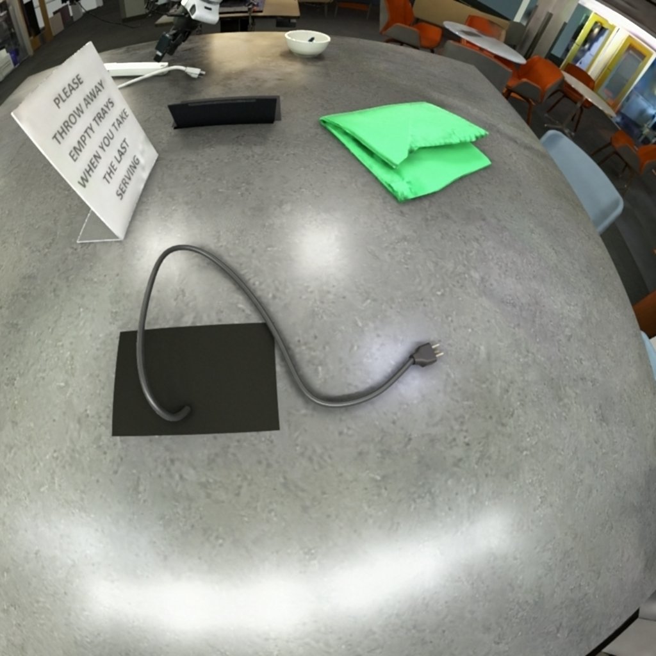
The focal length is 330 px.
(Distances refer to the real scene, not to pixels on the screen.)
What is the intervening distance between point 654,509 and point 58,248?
1.20m

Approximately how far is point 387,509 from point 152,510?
26.6 centimetres

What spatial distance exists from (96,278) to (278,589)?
464mm

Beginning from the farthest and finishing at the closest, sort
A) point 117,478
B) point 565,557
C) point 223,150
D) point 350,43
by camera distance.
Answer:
point 350,43 > point 223,150 > point 565,557 > point 117,478

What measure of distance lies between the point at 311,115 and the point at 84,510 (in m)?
0.78

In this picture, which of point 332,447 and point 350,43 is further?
point 350,43

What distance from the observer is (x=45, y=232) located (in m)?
0.41

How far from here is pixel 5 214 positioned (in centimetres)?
41.0

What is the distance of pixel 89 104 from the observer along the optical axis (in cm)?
30.8

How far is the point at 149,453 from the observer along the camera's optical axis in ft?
1.06

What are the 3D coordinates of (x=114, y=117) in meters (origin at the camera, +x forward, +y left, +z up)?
(0.369, 0.328, 0.324)

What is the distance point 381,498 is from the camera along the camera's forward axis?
1.127 ft

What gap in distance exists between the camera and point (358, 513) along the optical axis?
13.12 inches

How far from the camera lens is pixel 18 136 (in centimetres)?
50.3

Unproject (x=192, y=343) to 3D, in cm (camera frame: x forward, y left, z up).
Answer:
(38.2, 16.4, -1.9)

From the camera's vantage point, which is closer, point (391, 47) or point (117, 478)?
point (117, 478)

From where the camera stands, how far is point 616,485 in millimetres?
381
